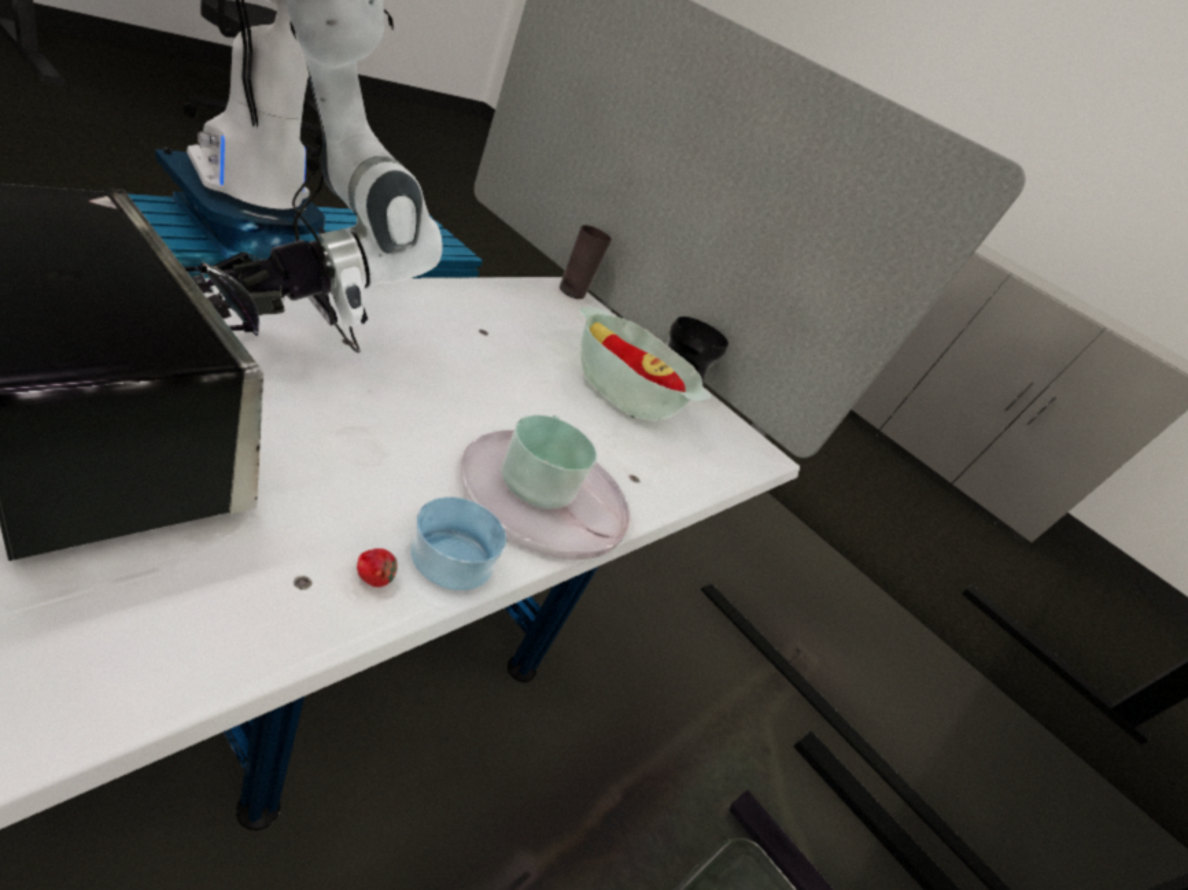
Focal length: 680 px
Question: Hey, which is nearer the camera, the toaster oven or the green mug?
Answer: In this photo, of the toaster oven and the green mug, the one closer to the camera is the toaster oven.

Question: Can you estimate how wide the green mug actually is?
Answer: The estimated width of the green mug is 12.0 centimetres.

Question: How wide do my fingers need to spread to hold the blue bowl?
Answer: Edge to edge, the blue bowl spans 10.5 centimetres.

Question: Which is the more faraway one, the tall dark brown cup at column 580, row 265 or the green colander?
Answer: Out of the tall dark brown cup at column 580, row 265 and the green colander, the one further from the camera is the tall dark brown cup.

